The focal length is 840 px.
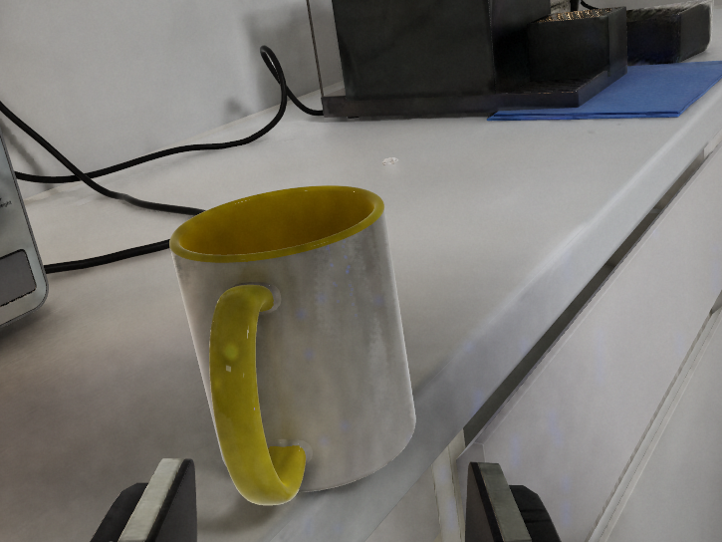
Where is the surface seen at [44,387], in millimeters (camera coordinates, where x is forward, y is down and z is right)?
(434, 60, -165)

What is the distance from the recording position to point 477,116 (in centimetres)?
90.0

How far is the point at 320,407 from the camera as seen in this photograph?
0.980ft

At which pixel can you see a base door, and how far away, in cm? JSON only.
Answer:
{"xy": [657, 494], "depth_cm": 74.3}

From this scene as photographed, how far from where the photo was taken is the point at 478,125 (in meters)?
0.858

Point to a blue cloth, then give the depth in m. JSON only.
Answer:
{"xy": [663, 85], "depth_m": 0.871}

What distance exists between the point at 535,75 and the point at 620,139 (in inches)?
10.18

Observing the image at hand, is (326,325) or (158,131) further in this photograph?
(158,131)

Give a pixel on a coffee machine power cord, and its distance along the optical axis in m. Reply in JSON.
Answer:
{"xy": [92, 174], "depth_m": 0.847}

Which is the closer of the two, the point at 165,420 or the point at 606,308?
the point at 165,420

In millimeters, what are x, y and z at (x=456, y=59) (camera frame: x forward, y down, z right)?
(883, -223, 101)

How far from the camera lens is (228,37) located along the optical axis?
1.065 meters

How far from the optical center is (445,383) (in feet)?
1.283

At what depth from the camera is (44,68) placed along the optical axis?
0.850 m

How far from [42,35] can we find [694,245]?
26.58 inches

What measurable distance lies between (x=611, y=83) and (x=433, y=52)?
0.662 ft

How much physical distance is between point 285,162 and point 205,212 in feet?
1.655

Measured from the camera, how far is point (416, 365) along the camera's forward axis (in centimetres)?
39.3

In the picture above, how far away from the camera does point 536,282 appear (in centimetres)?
47.4

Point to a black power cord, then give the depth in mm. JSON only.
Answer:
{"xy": [48, 146], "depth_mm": 814}

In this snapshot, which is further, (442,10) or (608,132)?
(442,10)
